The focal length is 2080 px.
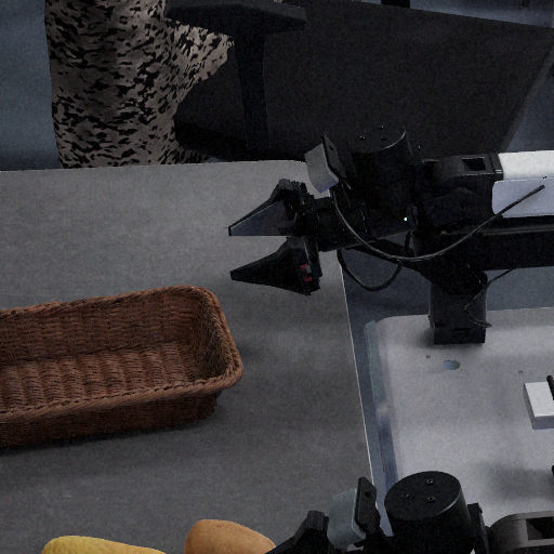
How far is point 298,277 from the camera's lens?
7.131ft

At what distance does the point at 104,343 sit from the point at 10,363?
103 mm

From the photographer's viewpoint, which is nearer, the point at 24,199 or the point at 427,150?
the point at 24,199

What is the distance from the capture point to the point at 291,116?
339.4 cm

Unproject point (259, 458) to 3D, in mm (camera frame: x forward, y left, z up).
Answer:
(2097, 18, -183)

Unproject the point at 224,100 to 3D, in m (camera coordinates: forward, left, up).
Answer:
(3.447, 0.087, 0.293)

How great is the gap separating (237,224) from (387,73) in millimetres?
1326

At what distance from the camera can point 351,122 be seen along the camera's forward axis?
11.061 feet

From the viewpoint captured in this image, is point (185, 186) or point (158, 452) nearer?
point (158, 452)

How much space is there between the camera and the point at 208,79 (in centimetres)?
351.3

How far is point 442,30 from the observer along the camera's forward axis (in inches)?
144.30

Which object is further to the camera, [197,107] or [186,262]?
[197,107]

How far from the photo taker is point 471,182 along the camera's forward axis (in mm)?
2173

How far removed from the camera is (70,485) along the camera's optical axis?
206.3cm

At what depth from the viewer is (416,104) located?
3424 mm

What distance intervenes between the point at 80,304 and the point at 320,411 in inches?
11.33

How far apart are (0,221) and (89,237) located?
118 millimetres
